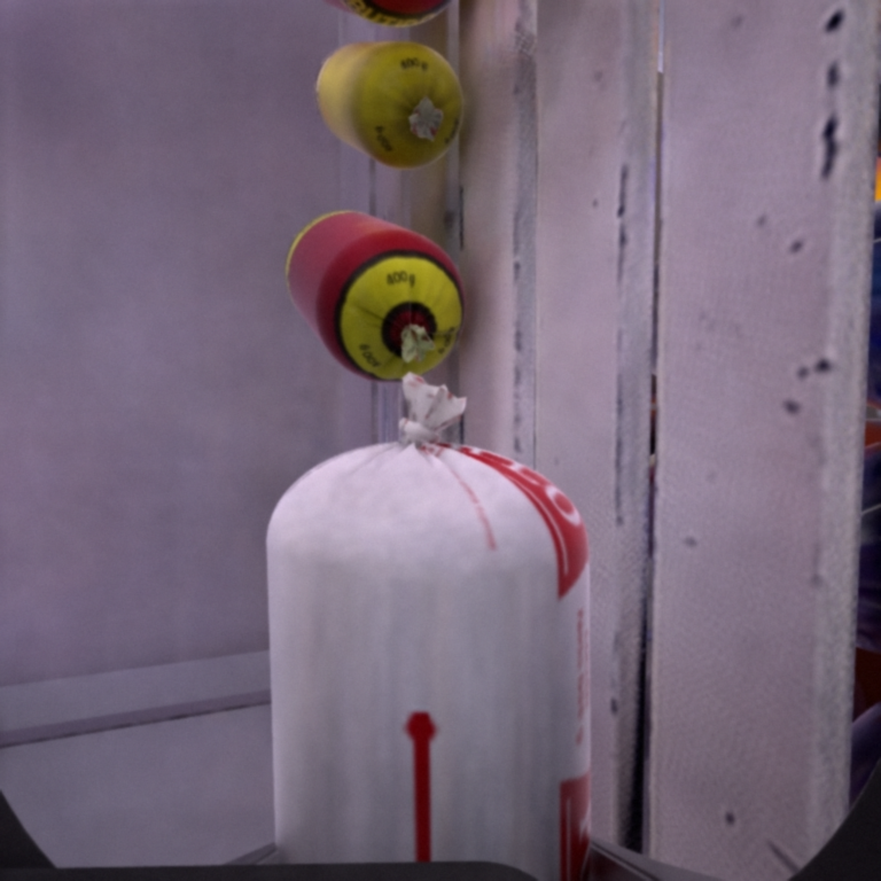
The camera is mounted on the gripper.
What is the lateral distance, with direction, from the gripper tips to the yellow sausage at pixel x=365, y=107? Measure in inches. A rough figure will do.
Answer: 1 to the left
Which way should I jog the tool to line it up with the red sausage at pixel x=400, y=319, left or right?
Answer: left
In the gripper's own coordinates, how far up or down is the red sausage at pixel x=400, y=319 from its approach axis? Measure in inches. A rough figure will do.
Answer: 4 up
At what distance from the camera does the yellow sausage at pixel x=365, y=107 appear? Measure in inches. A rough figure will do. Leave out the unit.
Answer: 10
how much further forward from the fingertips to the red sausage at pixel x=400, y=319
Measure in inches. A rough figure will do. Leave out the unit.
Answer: 6
